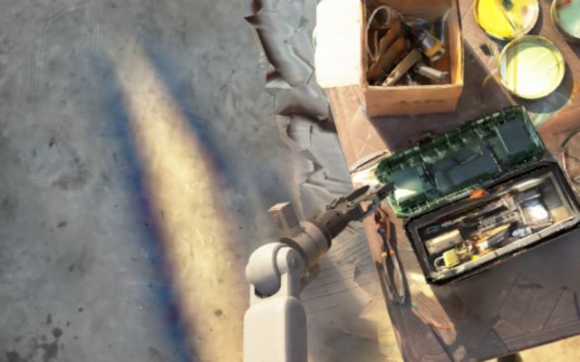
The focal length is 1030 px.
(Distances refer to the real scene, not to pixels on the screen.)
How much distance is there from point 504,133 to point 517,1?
0.30m

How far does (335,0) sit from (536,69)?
1.460ft

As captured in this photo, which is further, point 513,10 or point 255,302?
point 513,10

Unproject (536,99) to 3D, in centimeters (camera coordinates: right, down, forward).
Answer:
(49.7, -16.5, 207.4)

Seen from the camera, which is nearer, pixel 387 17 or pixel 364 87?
pixel 364 87

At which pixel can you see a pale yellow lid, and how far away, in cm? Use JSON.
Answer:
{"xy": [532, 59], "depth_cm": 209.4}

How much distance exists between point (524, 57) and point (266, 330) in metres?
0.80

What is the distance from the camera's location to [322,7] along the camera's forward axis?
1.99 meters

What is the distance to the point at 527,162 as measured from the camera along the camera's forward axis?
1.97 metres

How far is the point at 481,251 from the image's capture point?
1.96m

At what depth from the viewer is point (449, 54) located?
6.920 feet

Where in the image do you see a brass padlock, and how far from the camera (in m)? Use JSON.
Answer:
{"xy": [451, 255], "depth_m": 1.950}

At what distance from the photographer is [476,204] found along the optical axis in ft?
6.46

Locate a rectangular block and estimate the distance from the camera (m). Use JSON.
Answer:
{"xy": [457, 237], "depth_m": 1.961}

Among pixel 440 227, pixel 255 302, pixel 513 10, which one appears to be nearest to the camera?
pixel 255 302

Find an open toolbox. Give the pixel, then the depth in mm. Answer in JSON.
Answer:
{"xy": [506, 150], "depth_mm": 1994}

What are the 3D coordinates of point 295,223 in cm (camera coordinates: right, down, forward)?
(1.1, 7.6, 185.5)

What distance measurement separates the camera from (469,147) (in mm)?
2046

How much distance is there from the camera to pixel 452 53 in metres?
2.06

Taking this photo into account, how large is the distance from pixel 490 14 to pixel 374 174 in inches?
16.54

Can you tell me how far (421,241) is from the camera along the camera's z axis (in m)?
1.97
